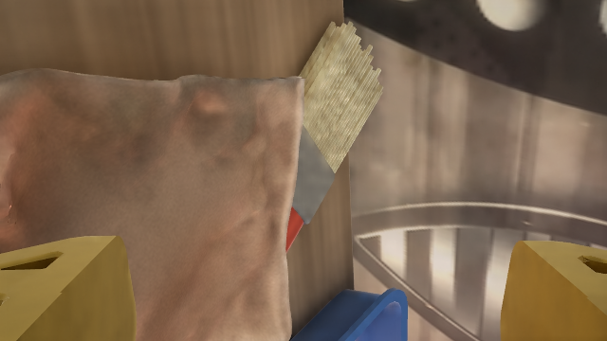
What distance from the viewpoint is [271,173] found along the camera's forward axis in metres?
0.261

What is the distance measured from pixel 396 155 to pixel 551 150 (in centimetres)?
10.6

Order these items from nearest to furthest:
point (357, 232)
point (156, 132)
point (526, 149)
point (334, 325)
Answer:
point (156, 132) < point (334, 325) < point (526, 149) < point (357, 232)

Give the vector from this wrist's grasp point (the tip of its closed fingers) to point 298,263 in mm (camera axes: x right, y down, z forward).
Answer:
(-4, 33, 276)

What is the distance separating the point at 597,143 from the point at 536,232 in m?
0.075

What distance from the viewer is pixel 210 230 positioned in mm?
238

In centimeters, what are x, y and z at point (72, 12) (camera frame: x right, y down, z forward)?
(-7.0, -4.8, 21.5)

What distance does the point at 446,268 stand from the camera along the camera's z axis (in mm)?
496

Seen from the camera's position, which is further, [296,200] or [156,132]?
[296,200]

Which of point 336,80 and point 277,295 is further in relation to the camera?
point 336,80

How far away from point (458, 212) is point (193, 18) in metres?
0.266

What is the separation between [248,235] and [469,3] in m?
0.212

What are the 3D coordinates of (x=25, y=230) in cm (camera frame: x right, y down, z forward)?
(-7.1, 1.5, 18.1)

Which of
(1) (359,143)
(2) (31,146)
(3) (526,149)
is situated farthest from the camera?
(1) (359,143)

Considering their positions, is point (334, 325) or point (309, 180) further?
point (334, 325)

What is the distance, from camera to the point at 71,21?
216 mm

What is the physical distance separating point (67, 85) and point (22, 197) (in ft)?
0.099

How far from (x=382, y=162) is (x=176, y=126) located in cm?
29.0

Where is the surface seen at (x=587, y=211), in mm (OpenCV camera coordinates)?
(163, 24, 408)

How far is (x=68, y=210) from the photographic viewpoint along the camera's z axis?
0.628 ft

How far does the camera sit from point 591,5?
35.5 centimetres

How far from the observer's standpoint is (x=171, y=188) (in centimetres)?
21.9

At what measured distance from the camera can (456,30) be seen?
407mm

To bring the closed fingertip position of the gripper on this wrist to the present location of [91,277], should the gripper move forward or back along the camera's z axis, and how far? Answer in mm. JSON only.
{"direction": "back", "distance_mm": 16}

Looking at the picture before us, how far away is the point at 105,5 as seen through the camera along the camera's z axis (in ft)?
0.736

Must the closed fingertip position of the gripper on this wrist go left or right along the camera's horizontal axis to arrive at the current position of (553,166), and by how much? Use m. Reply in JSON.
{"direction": "right", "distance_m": 0.142}

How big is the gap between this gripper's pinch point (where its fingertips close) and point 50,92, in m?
0.117
